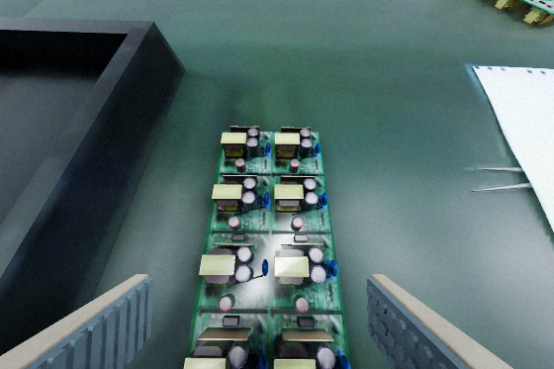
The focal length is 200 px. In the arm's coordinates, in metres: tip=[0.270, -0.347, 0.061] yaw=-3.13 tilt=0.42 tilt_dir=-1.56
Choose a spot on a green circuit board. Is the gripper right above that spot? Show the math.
Green circuit board: at (289, 343)
Where the gripper would land: (263, 284)
Offset right in the image ≈ 0.013 m
Offset up in the image ≈ -0.023 m
Image right, in the arm's axes = (cos(yaw), sin(yaw)) = (cos(-3.13), sin(-3.13)) = (-1.000, -0.012)
Image up, in the arm's axes = (-sin(yaw), cos(yaw)) = (0.012, -1.000)
Move = offset right × image right + offset up × image up = 0.013 × (-1.000, -0.012) + (-0.023) × (0.012, -1.000) = (-0.013, 0.023) m
Target = tip + move = (0.270, -0.347) + (-0.013, 0.023) = (0.257, -0.324) m
Distance to move = √((-0.013)² + 0.023²) = 0.026 m
Lined up (within 0.02 m)? 0.026 ≥ 0.02, so no
